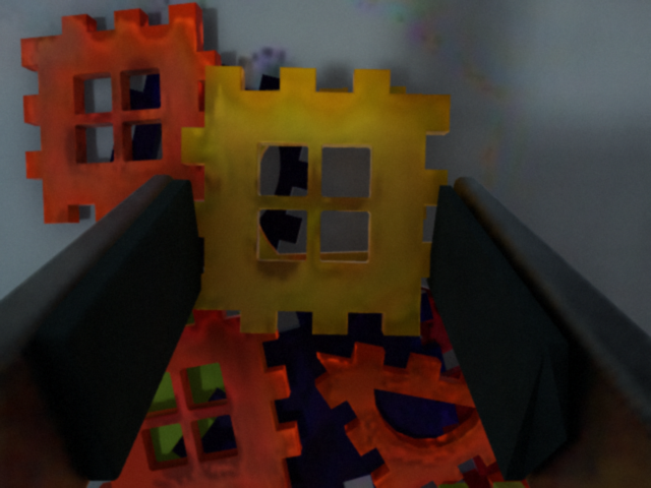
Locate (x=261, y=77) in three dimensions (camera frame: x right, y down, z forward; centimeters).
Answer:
(-1.6, -4.2, 10.9)

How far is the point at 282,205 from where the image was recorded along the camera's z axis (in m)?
0.08

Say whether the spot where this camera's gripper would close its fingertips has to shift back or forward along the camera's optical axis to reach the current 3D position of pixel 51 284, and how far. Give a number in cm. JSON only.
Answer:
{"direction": "back", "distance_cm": 3.7}

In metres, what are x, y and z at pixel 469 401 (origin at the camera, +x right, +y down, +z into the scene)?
(0.035, 0.038, 0.106)

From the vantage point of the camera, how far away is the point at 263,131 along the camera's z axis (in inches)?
3.26

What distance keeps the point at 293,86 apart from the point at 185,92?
3.5cm

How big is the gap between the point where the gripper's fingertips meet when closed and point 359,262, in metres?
0.01

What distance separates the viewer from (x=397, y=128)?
0.08 metres

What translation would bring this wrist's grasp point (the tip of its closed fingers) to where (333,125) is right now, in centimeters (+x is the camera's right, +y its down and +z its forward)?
(0.3, -2.0, 0.0)

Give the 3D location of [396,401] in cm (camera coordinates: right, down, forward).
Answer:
(1.8, 3.9, 11.0)

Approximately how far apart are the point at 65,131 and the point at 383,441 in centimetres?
10.9

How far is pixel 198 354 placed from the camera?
10.3 centimetres

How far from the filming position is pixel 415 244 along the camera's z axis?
8.4 centimetres

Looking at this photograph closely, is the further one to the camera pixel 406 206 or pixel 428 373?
pixel 428 373

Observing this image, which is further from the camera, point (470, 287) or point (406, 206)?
point (406, 206)

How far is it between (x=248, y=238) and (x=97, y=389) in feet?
0.14

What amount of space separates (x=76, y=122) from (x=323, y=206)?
0.228ft

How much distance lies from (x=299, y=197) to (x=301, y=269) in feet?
0.04

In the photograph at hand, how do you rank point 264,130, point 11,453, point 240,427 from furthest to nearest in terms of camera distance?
1. point 240,427
2. point 264,130
3. point 11,453

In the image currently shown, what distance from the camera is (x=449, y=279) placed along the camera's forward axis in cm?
7.2

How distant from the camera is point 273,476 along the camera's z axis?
0.10 metres

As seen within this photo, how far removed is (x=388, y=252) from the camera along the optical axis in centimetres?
8.4

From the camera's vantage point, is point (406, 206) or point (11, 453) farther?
point (406, 206)

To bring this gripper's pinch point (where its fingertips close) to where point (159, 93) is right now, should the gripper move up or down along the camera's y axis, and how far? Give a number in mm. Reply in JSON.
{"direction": "up", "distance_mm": 36}

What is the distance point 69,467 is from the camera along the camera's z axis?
46 millimetres

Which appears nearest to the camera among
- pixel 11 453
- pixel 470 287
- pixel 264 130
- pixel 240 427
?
pixel 11 453

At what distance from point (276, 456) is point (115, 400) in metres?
0.06
